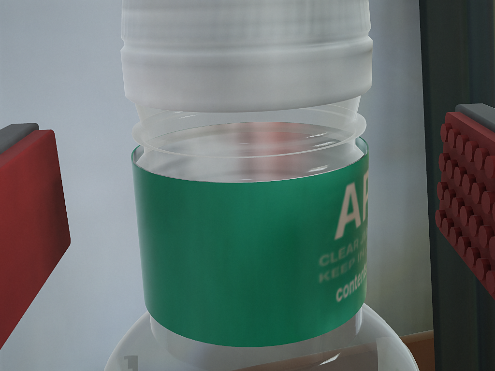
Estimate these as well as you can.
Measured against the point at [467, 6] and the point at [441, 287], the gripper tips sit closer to the point at [467, 6].
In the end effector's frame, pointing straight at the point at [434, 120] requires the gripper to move down.
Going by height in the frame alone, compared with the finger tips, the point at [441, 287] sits lower.
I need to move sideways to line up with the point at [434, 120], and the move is 85 millimeters right.
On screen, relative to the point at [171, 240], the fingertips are higher.
